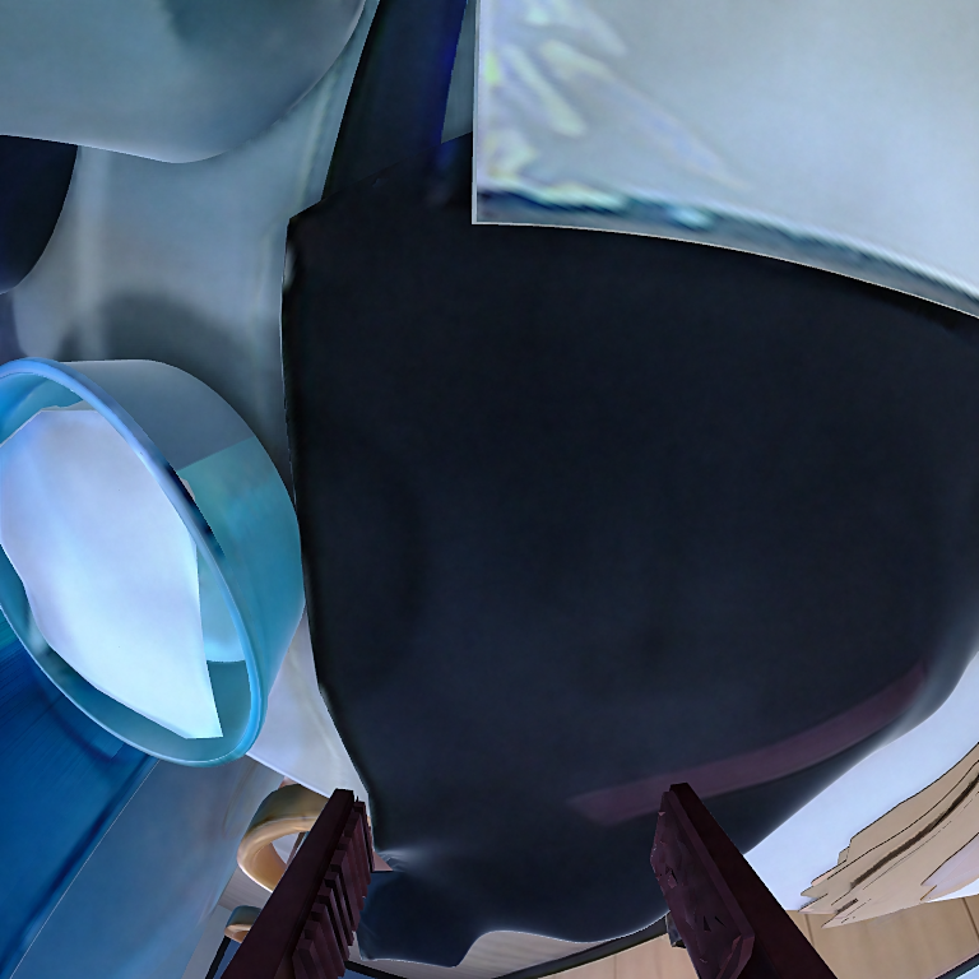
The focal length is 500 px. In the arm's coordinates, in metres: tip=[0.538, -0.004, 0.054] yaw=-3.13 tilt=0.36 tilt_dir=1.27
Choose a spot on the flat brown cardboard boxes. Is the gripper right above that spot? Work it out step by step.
Flat brown cardboard boxes: at (891, 884)
Going straight down, the gripper lands at: (530, 663)
Error right in the image ≈ 0.310 m
Error up in the image ≈ -0.268 m
Image right, in the arm's axes = (cos(yaw), sin(yaw)) = (cos(-3.13), sin(-3.13)) = (-1.000, -0.012)
Image up, in the arm's axes = (-sin(yaw), cos(yaw)) = (0.012, -1.000)
Move = error right × image right + error up × image up = 0.310 × (-1.000, -0.012) + (-0.268) × (0.012, -1.000) = (-0.313, 0.264) m
Target = tip + move = (0.538, -0.004) + (-0.313, 0.264) = (0.225, 0.260) m
Distance to move = √((-0.313)² + 0.264²) = 0.409 m
Lined up (within 0.02 m)? 0.409 ≥ 0.02, so no
